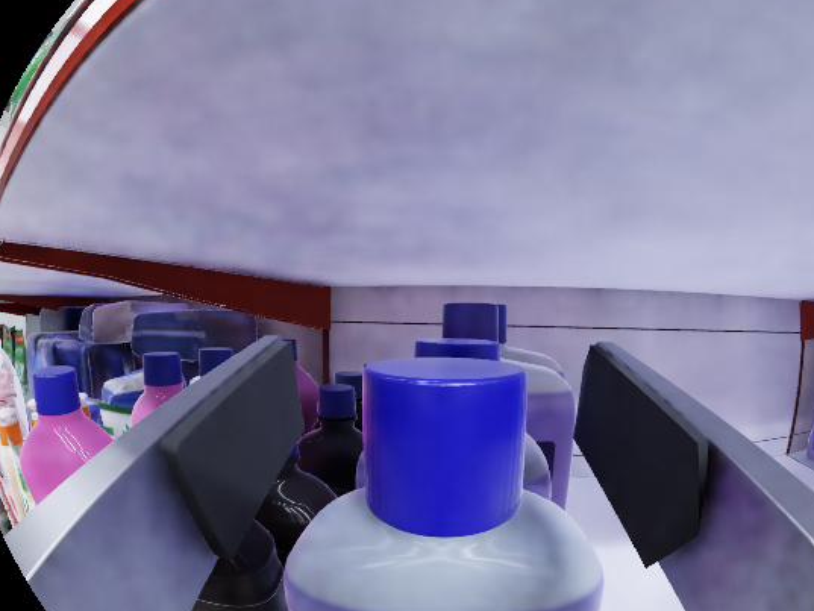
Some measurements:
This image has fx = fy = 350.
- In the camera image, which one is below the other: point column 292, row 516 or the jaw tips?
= point column 292, row 516
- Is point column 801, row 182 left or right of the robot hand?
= right
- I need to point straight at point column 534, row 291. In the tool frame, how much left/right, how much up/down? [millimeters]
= right: 136 / down: 59
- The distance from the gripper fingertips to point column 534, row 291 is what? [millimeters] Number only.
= 446
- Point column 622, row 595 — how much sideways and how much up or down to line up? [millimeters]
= right: 158 / down: 266
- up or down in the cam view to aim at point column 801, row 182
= up
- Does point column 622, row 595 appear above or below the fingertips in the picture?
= below
